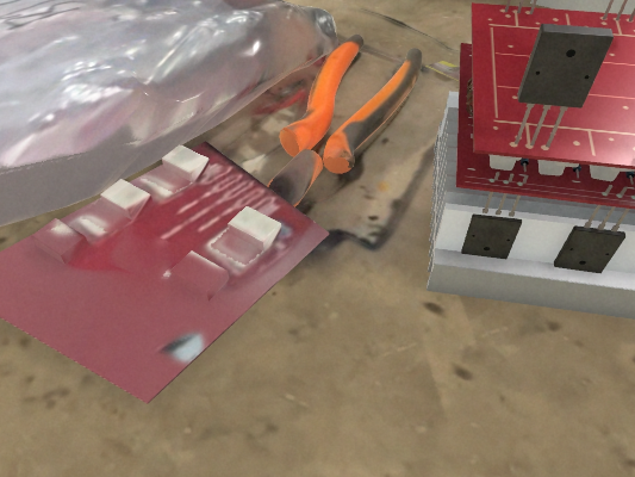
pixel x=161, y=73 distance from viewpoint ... 0.317 m.
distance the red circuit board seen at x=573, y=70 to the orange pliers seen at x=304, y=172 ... 0.160 m.
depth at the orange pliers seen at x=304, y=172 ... 0.324 m.
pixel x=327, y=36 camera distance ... 0.392 m.
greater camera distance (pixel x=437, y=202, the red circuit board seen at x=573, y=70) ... Pixel x=437, y=202.
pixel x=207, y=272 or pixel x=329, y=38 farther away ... Pixel x=329, y=38.
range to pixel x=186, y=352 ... 0.256 m.
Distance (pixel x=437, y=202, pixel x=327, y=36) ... 0.155 m.
